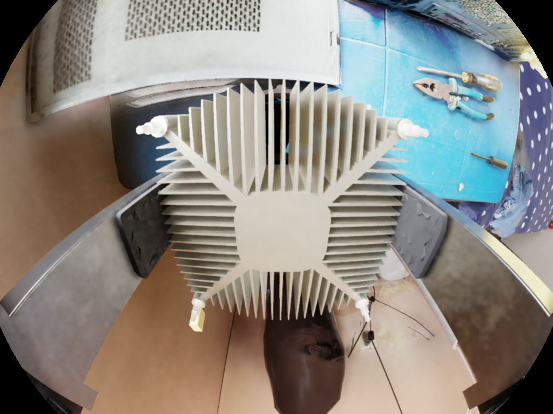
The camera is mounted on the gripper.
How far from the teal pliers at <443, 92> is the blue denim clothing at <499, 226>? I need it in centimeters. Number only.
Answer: 70.0
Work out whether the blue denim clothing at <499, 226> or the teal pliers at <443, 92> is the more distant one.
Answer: blue denim clothing
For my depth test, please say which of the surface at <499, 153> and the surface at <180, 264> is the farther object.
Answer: surface at <499, 153>
